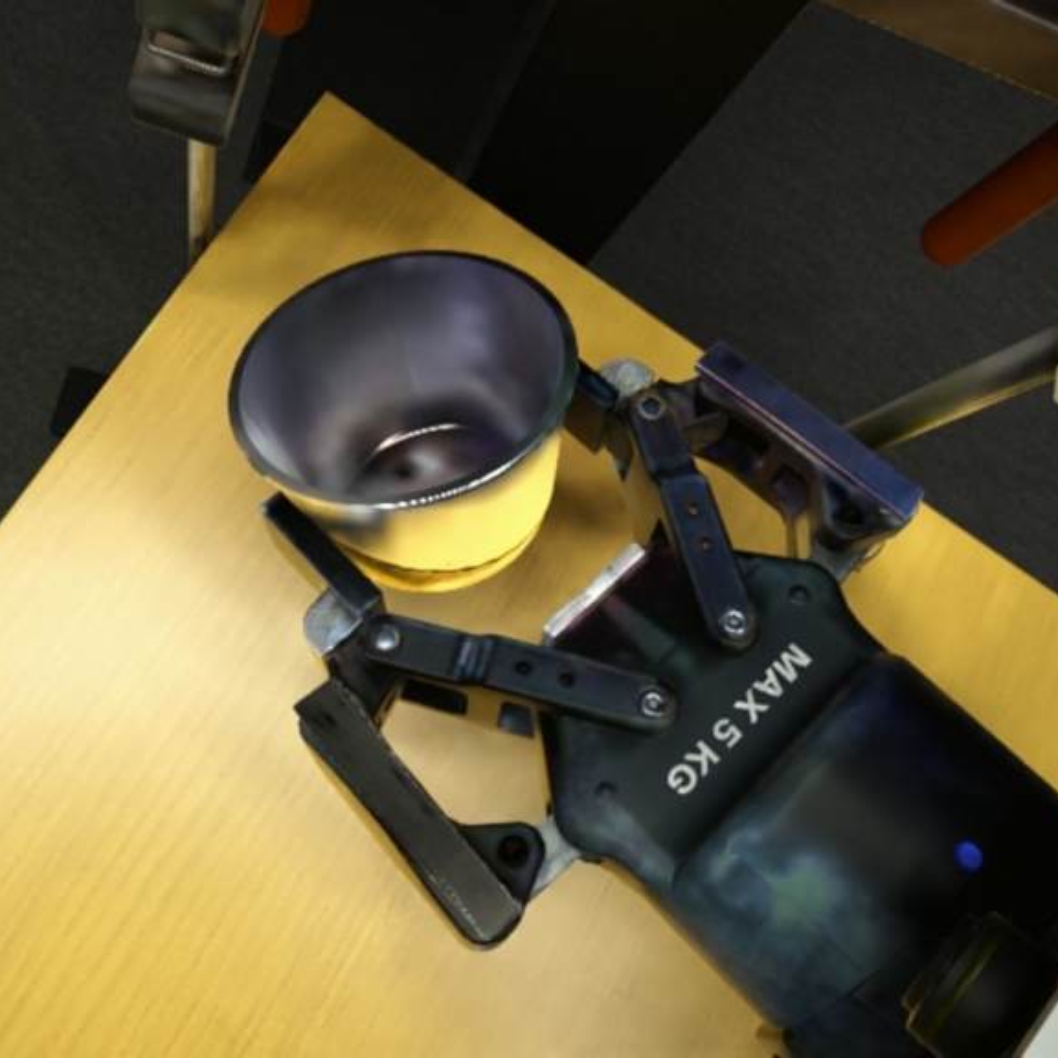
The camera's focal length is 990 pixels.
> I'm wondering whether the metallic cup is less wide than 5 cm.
no
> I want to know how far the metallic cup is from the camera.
26.4 cm
